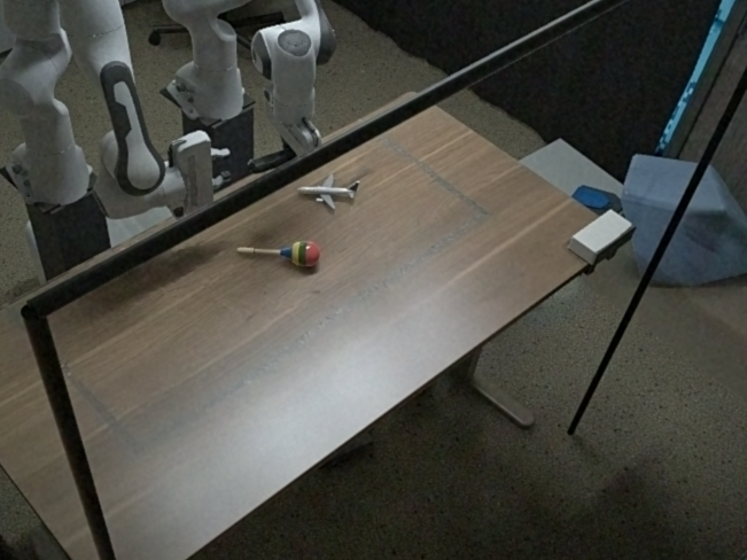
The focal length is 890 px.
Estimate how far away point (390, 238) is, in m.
2.125
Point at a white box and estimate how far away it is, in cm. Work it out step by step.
Position in the image: (613, 233)
Edge pixels: (590, 223), (612, 252)
Span in pixels = sqrt((612 - 590)^2 + (252 - 223)^2) = 36 px
True span ≈ 8.5 cm
Depth = focal length * true span / span in pixels = 890 * 8.5 / 36 = 210.1 cm
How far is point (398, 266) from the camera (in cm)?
206.7
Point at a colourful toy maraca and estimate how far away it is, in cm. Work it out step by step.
Position in the image: (306, 253)
Edge pixels: (237, 253), (319, 253)
Span in pixels = 319 - 237 = 82 px
True span ≈ 19.4 cm
Depth = focal length * true span / span in pixels = 890 * 19.4 / 82 = 210.6 cm
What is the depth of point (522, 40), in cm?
111.9
